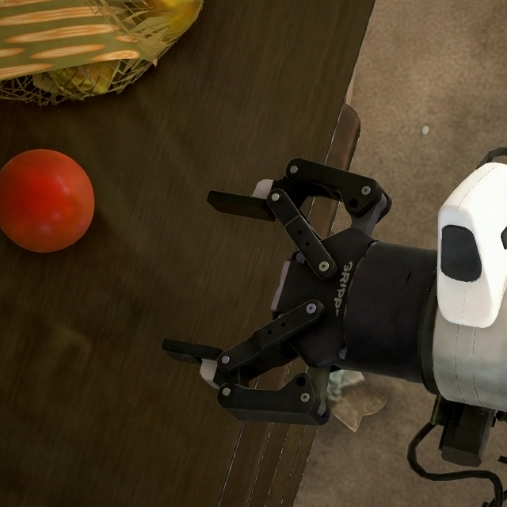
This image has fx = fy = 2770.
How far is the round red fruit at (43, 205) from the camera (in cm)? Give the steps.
Real size ≈ 6.0 cm
Endpoints: (43, 148), (43, 252)
Size in the image = 252 − 148 = 104 px
Distance from the camera = focal length × real size ÷ size in the image = 2770 × 6.0 ÷ 104 = 159.8 cm
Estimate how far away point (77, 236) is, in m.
1.61
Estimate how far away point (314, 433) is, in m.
3.04
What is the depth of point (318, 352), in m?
1.54
